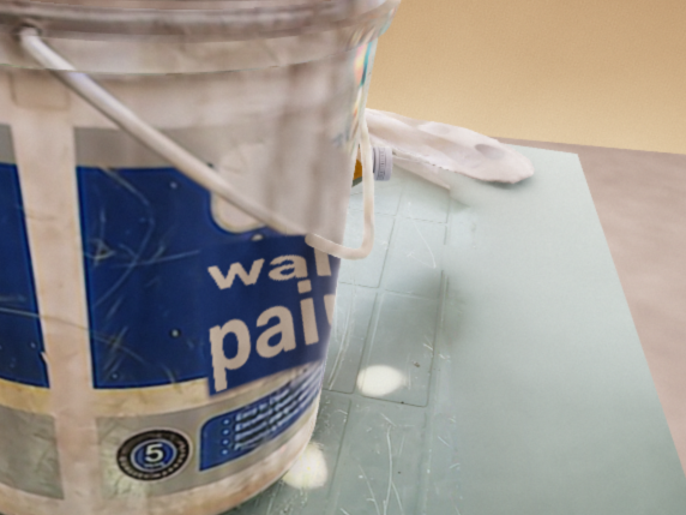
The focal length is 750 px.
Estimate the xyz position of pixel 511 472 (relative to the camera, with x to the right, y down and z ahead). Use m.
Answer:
(0.084, 0.107, 0.373)

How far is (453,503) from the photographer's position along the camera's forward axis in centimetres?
35.2

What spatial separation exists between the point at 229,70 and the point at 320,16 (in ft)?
0.11

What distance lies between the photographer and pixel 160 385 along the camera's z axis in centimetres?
27.6

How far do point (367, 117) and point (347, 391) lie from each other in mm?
355

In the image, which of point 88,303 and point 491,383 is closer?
point 88,303

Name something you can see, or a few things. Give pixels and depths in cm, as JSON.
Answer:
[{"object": "white cloth", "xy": [413, 143], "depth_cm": 71.4}]

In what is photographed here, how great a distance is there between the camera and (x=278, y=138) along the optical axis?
24.3cm

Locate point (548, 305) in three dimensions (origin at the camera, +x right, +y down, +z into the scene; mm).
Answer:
(139, 32, 507)

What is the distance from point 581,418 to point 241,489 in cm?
19.3

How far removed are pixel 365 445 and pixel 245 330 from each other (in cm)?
12.8

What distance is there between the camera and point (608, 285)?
0.54 m

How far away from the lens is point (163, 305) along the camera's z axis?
10.10 inches

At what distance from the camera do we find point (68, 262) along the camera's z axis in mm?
241

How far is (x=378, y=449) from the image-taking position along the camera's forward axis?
37.8 centimetres

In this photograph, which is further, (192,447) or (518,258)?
(518,258)

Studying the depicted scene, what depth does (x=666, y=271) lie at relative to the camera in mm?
2086

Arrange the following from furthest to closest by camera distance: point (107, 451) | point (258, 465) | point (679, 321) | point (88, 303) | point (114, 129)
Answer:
point (679, 321), point (258, 465), point (107, 451), point (88, 303), point (114, 129)
